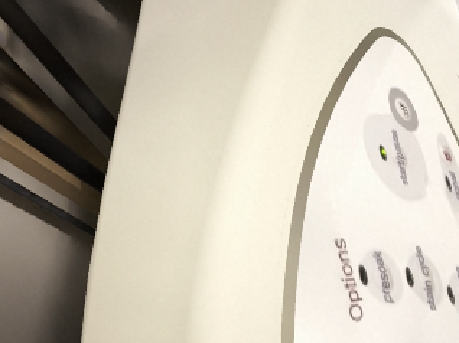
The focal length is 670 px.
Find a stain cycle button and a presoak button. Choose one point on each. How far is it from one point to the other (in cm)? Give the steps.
Stain cycle button: at (429, 278), depth ~ 22.9 cm
Presoak button: at (384, 278), depth ~ 21.2 cm
Gap across the image ~ 1.7 cm
Depth gap = 22.9 - 21.2 = 1.7 cm
Distance = sqrt(gap across the image**2 + depth gap**2) = sqrt(1.7**2 + 1.7**2) = 2.4 cm
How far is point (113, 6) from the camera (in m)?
0.955
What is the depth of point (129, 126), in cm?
23.8
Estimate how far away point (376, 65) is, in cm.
26.0
